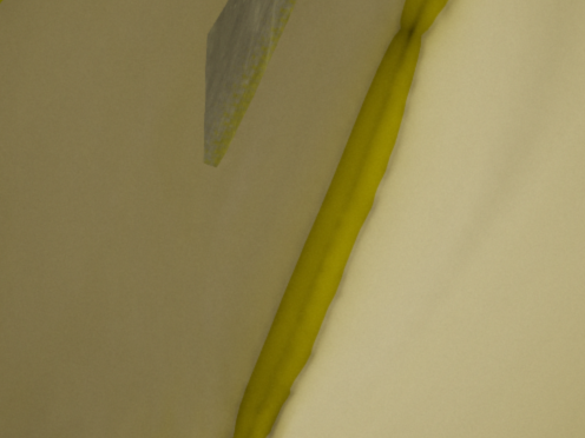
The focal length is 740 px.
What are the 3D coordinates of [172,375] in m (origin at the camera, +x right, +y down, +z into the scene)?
(-0.043, 0.056, 0.265)

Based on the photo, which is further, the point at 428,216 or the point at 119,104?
the point at 428,216

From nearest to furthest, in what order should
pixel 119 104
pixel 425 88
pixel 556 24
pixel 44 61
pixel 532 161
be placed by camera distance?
pixel 44 61 → pixel 119 104 → pixel 532 161 → pixel 556 24 → pixel 425 88

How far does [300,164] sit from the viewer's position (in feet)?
1.645

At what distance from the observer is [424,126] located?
0.525m

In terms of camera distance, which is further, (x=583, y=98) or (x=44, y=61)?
(x=583, y=98)

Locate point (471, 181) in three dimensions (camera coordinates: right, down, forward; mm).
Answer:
(84, -18, 346)

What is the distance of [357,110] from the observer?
572 mm

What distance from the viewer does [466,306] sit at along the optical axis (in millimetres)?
164

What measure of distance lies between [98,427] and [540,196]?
11.2 centimetres

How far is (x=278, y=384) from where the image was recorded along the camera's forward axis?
0.532m

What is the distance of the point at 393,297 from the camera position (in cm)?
40.4

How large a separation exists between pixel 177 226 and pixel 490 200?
0.112 m

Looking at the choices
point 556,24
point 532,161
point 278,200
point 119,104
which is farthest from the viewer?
point 278,200

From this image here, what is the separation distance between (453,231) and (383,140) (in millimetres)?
252

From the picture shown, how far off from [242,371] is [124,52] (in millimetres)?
396

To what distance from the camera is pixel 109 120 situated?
137mm

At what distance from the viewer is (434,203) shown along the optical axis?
42.5cm

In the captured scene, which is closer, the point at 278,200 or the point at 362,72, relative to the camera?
the point at 278,200

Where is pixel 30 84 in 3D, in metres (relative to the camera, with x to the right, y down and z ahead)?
(-0.025, -0.013, 0.071)

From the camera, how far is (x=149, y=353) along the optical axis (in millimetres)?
218

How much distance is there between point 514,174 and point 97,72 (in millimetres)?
165

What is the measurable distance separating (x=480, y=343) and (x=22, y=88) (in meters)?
0.071
